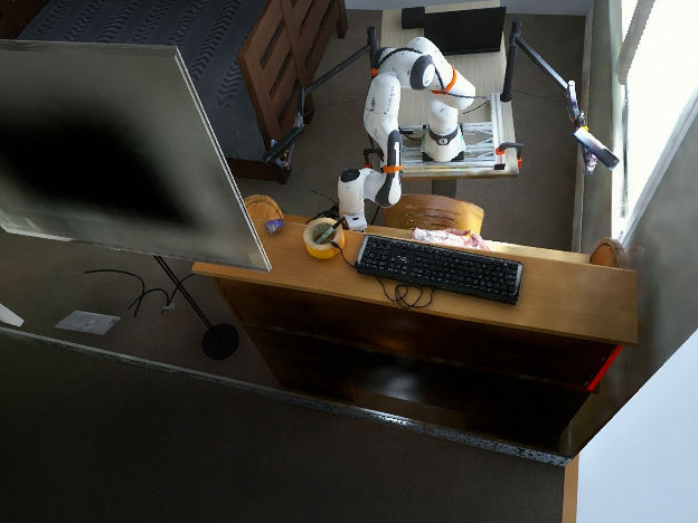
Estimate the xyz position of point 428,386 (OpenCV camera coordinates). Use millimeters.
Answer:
(308, 481, 2118)

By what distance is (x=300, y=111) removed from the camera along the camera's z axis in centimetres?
210.6

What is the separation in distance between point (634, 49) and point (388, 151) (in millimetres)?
1191

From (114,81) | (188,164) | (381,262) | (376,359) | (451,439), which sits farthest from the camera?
(451,439)

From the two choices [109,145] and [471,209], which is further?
[471,209]

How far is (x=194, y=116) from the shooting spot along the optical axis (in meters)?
1.058

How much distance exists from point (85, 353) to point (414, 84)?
7.161ft

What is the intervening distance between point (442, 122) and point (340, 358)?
99.6 cm

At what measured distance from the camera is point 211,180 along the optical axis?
3.991 ft

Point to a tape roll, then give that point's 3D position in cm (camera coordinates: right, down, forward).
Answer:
(326,222), at (-6.9, -11.6, 164.5)

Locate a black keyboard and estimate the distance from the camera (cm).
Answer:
(503, 286), 149.0 cm

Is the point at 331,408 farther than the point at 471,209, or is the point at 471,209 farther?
the point at 331,408

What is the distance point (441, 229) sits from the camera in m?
2.272

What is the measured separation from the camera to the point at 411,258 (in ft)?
5.171

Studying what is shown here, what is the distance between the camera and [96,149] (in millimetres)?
1230

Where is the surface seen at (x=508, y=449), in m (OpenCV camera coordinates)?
(0.667, 0.789, 2.313)

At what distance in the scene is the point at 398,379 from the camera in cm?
214.1

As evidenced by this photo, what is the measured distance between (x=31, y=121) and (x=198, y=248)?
1.643 ft

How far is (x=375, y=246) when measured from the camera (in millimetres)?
1608
